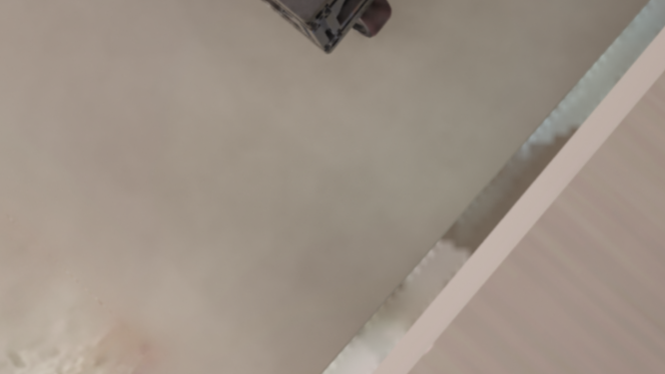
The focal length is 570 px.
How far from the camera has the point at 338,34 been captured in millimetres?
630

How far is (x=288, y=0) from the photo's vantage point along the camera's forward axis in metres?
0.52

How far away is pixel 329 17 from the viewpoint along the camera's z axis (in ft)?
1.83

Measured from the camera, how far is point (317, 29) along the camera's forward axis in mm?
554

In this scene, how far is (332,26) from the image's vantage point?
0.59 m

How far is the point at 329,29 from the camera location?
60.9 centimetres
